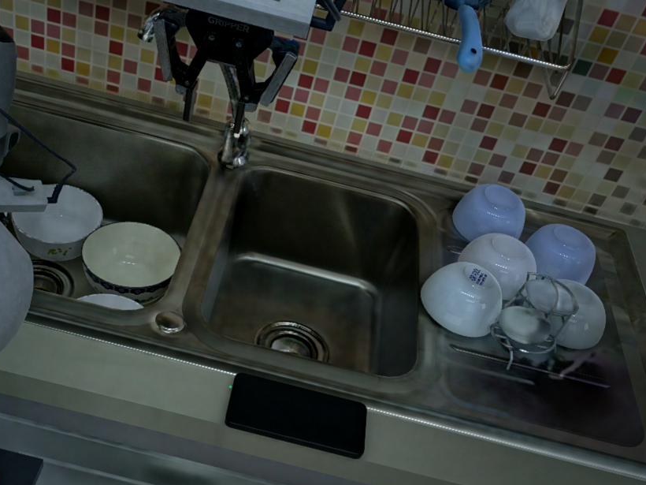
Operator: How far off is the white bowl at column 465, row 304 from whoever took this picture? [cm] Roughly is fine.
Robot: Roughly 101 cm
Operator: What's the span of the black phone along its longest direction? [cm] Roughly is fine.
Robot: Roughly 15 cm
